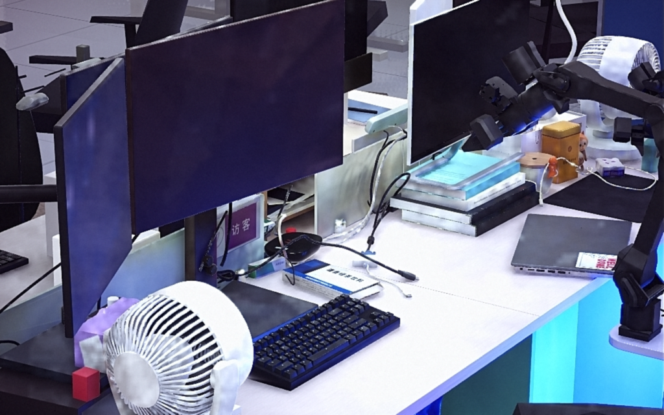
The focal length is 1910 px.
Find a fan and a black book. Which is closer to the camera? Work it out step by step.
Fan: pixel (142, 376), depth ≈ 287.2 cm
Black book: pixel (516, 194), depth ≈ 424.4 cm
Depths: 287.2 < 424.4
Closer to the camera: fan
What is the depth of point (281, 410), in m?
3.262
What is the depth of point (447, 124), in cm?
410.4
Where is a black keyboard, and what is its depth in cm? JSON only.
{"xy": [308, 341], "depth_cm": 346.1}
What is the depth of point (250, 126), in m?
3.516
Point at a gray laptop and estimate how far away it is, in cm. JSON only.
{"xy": [565, 246], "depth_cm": 399.2}
